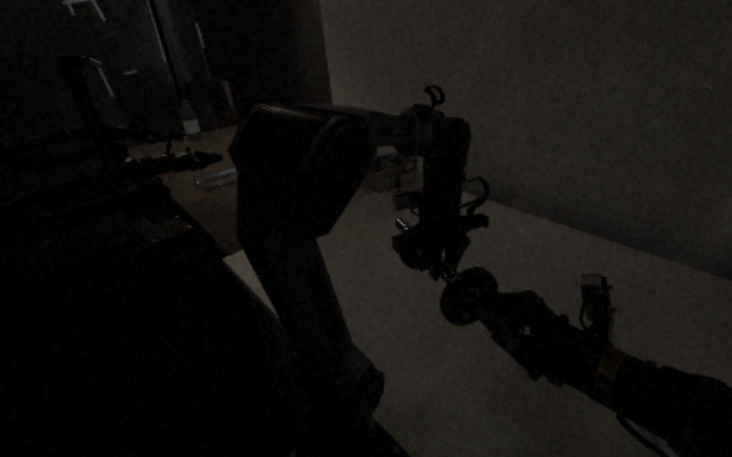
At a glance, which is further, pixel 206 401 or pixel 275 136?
pixel 206 401

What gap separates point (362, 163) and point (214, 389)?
153.8 centimetres

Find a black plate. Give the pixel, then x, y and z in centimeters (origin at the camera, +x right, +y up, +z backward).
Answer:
(452, 296), at (12.4, -9.1, -48.4)

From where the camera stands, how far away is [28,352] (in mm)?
1117

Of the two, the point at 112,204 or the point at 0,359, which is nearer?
the point at 112,204

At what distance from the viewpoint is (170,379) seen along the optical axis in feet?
4.363

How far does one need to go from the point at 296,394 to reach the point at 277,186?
3.902ft

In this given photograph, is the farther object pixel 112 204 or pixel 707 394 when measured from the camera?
pixel 112 204

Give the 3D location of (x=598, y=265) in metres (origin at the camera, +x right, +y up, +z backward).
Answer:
(0.564, -0.087, -0.794)

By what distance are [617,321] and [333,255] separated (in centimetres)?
65.3

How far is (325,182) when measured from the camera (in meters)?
0.246

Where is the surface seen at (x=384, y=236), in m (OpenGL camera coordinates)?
(0.062, -0.018, -1.001)

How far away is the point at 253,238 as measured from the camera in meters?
0.268

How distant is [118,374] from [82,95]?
0.894m

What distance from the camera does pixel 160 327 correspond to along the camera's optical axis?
1618mm

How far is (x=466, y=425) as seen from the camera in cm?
53.7

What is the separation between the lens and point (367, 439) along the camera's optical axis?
1.506 feet

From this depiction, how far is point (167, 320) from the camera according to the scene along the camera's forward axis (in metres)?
1.649
